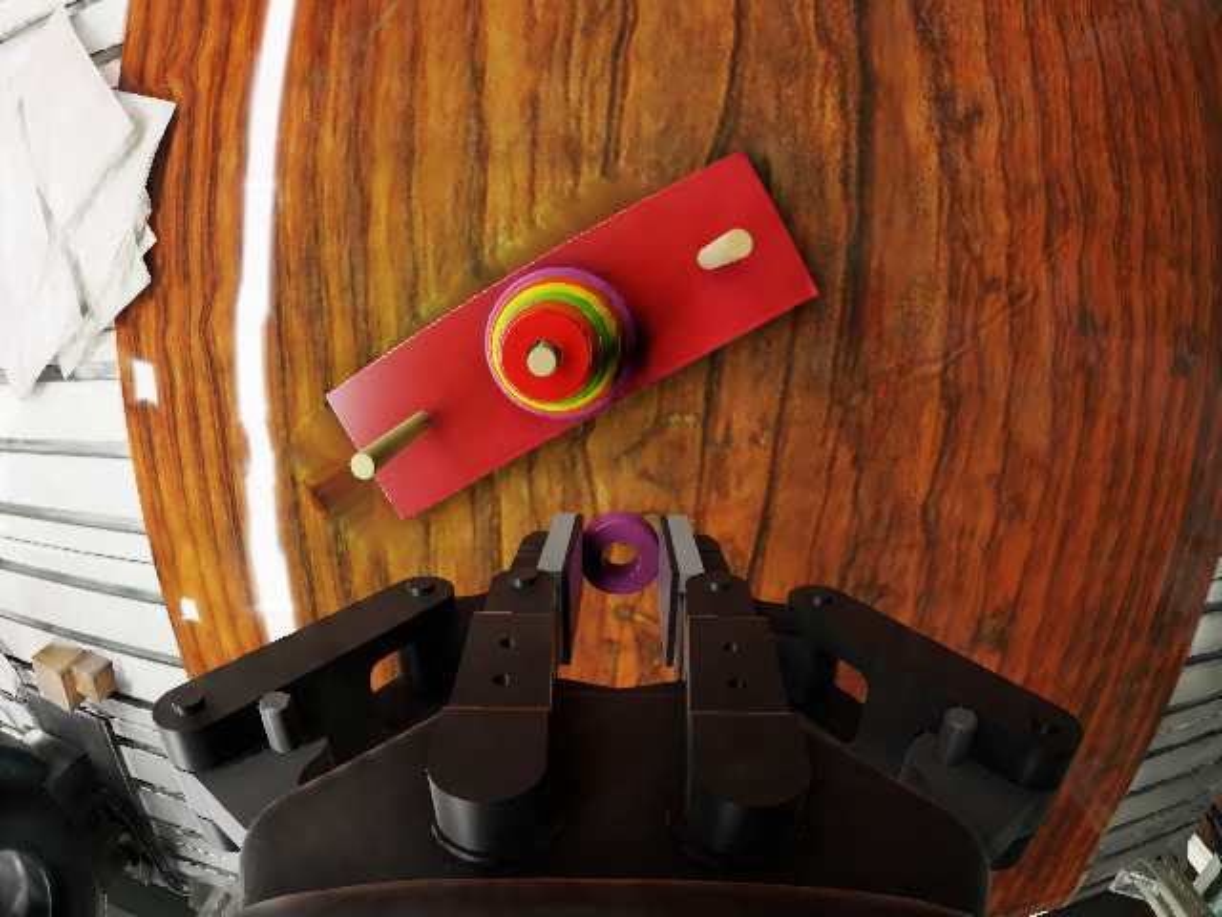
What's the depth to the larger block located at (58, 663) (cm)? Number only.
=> 25.8
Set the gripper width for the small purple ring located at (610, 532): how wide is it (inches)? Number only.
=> 0.7
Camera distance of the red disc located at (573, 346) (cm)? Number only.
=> 16.8
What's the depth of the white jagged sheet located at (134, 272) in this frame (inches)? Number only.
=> 8.5
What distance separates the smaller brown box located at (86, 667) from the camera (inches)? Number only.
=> 10.5
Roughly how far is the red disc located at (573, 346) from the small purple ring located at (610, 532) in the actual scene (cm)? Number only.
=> 5.1
